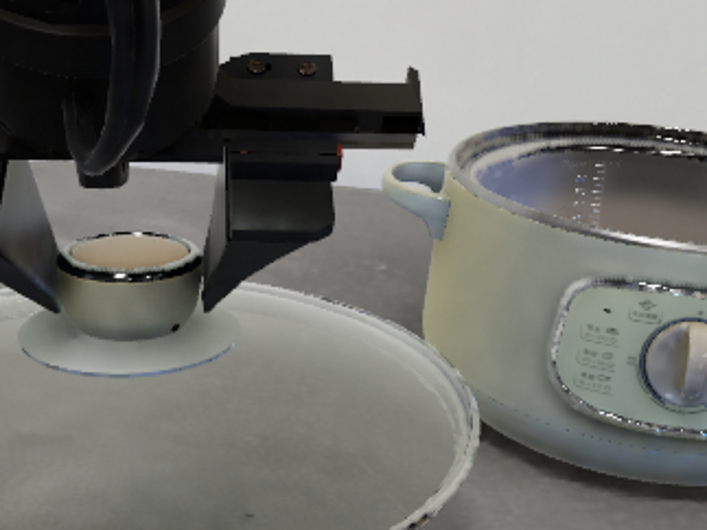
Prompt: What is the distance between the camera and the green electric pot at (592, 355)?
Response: around 45.5 centimetres

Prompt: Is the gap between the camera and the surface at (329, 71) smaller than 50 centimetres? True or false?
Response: true

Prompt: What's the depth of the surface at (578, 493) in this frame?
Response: around 49.5 centimetres

